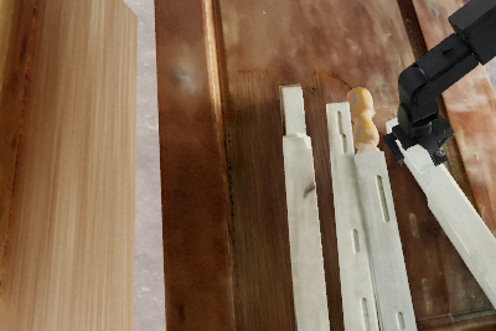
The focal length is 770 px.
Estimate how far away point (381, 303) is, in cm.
152.8
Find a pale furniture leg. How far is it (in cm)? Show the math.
Location: (352, 215)
Edge pixels: (336, 228), (365, 225)
Apparent size = sqrt((365 - 336)**2 + (228 - 225)**2) = 29 px
Real size ~ 6.4 cm
Distance = focal length * real size / apparent size = 770 * 6.4 / 29 = 169.9 cm
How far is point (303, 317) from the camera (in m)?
1.523
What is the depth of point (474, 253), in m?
1.581
